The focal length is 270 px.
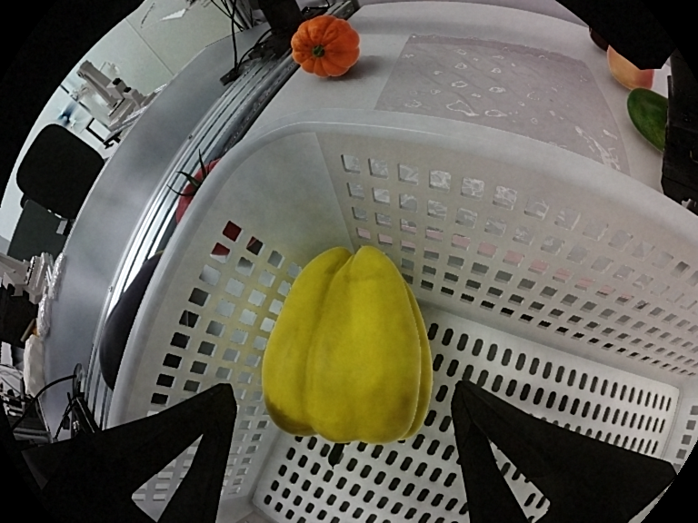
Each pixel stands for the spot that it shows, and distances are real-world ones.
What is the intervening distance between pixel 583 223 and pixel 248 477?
223 millimetres

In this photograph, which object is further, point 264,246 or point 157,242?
point 157,242

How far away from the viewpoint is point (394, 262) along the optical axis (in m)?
0.14

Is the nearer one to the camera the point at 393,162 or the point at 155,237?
the point at 393,162

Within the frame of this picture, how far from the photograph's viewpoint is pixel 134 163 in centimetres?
37.8

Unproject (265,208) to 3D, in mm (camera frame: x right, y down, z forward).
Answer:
(-37, -24, 115)

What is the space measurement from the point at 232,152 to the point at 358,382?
0.10m

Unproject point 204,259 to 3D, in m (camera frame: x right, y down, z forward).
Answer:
(-0.058, -0.001, 0.097)

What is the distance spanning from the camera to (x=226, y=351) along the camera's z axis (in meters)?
0.19

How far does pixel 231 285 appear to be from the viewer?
207 mm

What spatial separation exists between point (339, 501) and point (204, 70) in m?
0.76

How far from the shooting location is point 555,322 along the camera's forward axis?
106mm

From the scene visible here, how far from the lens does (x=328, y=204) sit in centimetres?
12.4

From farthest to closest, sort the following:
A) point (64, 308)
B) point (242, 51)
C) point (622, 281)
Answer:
point (242, 51), point (64, 308), point (622, 281)

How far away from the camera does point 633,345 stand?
81mm

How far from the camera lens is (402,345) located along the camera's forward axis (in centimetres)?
8.7

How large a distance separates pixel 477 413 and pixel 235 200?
0.386 ft

